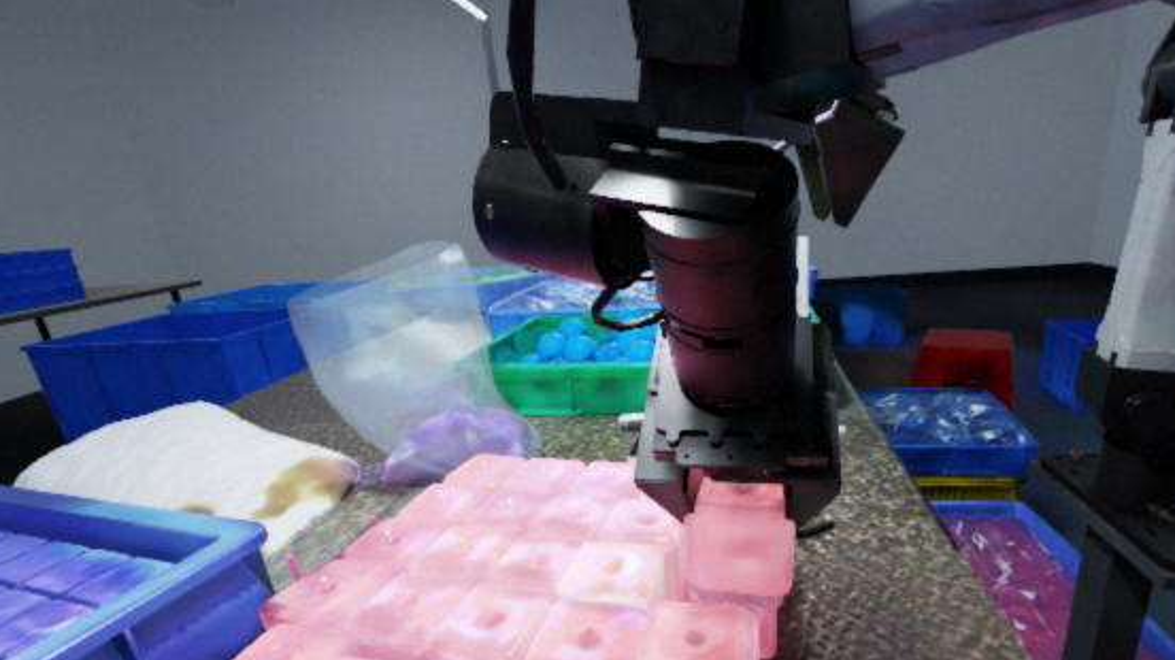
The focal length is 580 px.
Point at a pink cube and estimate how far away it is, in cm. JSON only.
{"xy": [609, 631], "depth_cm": 30.9}
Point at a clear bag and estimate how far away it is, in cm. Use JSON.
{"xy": [396, 309], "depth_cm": 66.2}
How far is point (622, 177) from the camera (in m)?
0.209
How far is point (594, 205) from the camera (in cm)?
21.2
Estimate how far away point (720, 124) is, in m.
0.169
